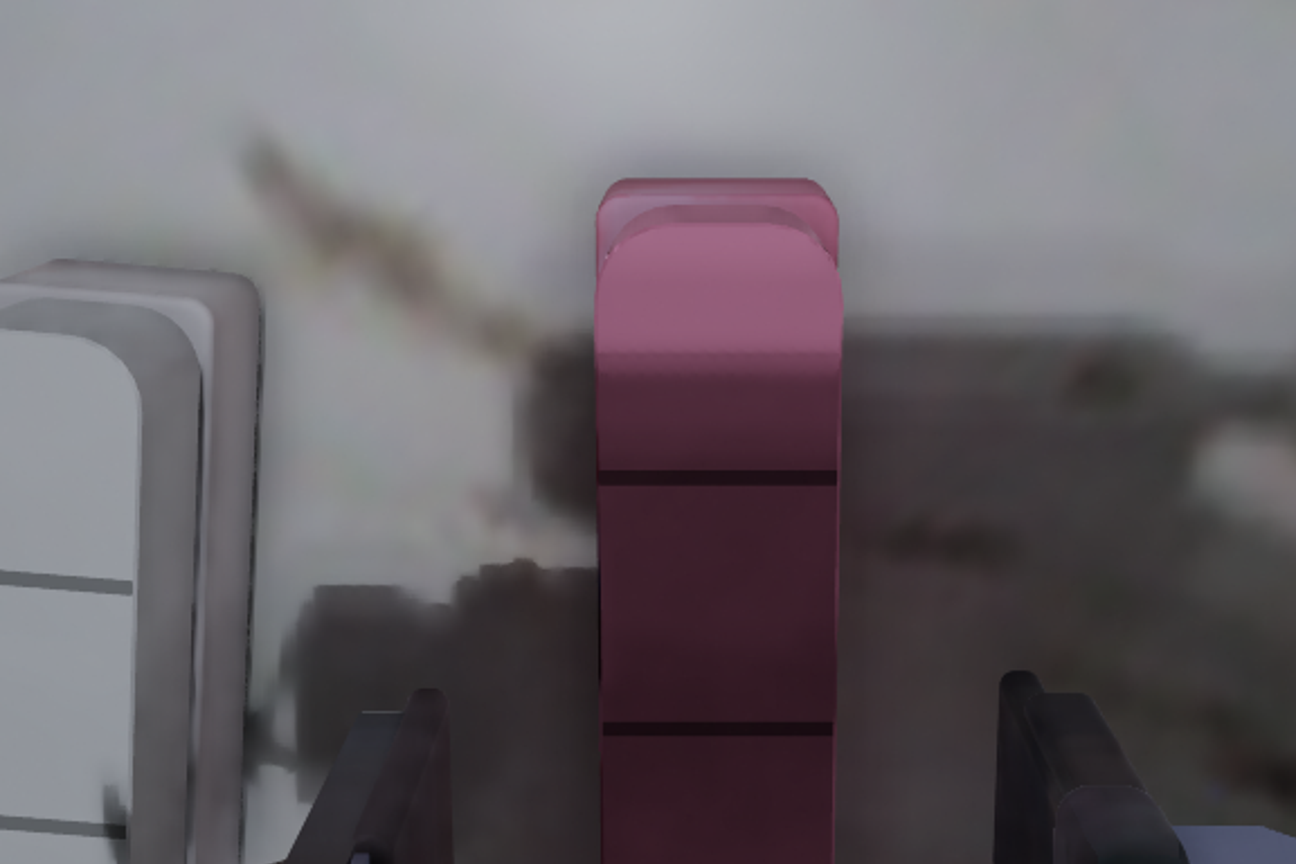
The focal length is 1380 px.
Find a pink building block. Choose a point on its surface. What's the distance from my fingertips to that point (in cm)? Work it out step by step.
Where the fingertips would meet: pixel (722, 762), depth ≈ 15.6 cm
Pink building block: pixel (752, 403), depth ≈ 16.2 cm
Ahead = object depth - fingertip depth = 16.2 - 15.6 = 0.6 cm
Right of the fingertips ≈ 0.4 cm
Down from the fingertips ≈ -4.0 cm
Total distance = √(ahead² + right² + down²) = √(0.6² + 0.4² + (-4.0)²) = 4.1 cm
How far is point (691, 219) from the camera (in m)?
0.164
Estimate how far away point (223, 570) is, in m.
0.194
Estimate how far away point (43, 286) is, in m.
0.181
